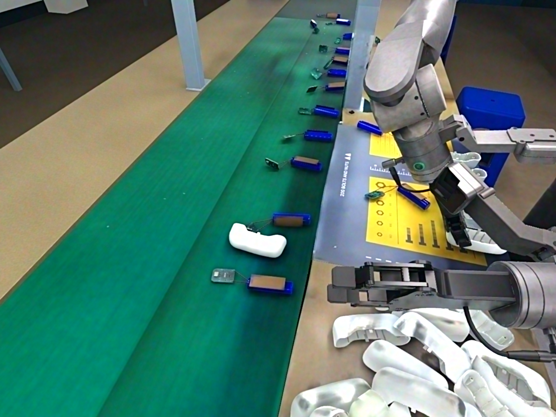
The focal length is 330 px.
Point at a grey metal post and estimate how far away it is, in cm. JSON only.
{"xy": [361, 22], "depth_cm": 76.0}
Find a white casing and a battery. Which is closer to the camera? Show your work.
White casing: at (362, 322), depth ≈ 42.0 cm
Battery: at (271, 281), depth ≈ 48.3 cm
Comparison: 42.0 < 48.3
Answer: white casing
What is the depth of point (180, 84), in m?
1.010
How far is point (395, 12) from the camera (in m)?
1.695
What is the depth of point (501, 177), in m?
1.919
